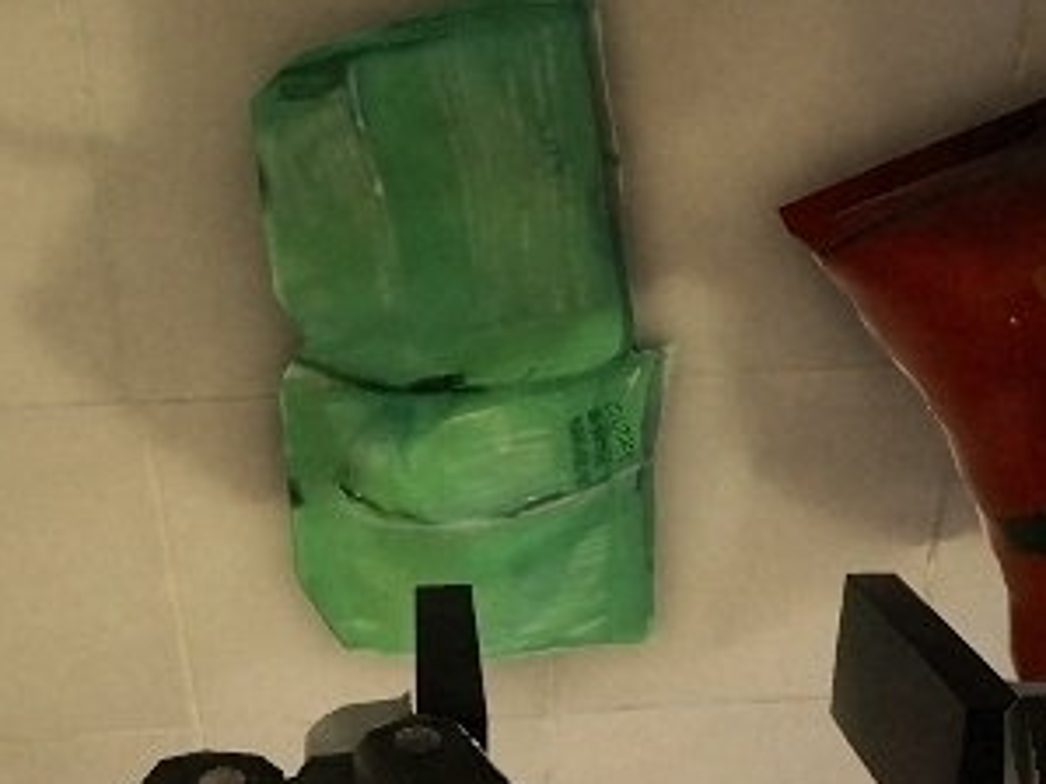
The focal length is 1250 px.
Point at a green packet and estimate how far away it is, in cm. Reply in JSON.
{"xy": [529, 467], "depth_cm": 32.2}
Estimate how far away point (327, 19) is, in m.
0.285
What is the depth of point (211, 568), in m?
0.356
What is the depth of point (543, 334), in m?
0.308
